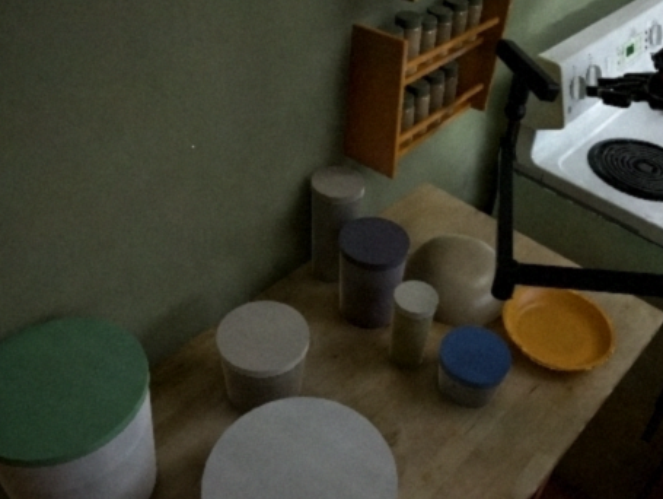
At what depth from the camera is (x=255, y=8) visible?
0.826 metres

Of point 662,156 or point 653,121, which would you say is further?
point 653,121

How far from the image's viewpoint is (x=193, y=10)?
761 mm

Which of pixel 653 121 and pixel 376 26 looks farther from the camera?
pixel 653 121

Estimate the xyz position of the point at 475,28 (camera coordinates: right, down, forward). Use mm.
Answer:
(237, -363, 1096)

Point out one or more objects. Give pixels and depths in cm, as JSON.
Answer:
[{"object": "tub", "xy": [98, 428], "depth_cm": 72.2}, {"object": "orange bowl", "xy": [548, 326], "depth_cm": 111.4}]

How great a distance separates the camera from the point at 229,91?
34.02 inches

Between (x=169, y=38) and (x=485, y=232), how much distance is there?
2.434ft

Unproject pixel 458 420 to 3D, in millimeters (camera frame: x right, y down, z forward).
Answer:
(181, 244, 979)

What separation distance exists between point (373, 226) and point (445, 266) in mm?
148

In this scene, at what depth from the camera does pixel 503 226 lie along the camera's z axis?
97.9cm

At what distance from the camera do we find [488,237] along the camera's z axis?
128.3 cm

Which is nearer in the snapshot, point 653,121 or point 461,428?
point 461,428

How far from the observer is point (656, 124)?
1.633m

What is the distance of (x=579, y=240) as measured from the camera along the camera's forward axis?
4.822 feet

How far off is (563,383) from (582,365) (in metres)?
0.043

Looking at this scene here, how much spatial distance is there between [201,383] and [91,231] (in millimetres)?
305

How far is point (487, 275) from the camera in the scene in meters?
1.111
